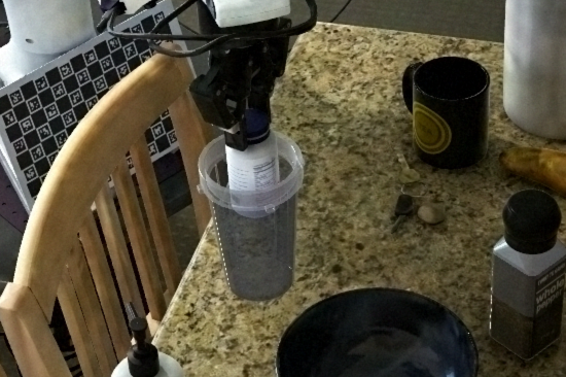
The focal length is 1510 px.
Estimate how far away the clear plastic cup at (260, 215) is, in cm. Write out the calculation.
Physical size ≈ 8.7 cm
Edges: (211, 212), (297, 218)
Size in the image = √((297 − 211)² + (218 − 212)²) = 86 px
Depth = focal length × physical size / size in the image = 1510 × 8.7 / 86 = 152.8 cm
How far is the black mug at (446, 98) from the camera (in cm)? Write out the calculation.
Physical size ≈ 12.6 cm
Edges: (446, 56), (446, 169)
Size in the image = 169 − 56 = 113 px
Depth = focal length × physical size / size in the image = 1510 × 12.6 / 113 = 168.4 cm
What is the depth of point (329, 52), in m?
1.89
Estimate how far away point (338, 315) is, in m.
1.46
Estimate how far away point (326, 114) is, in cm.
178.6
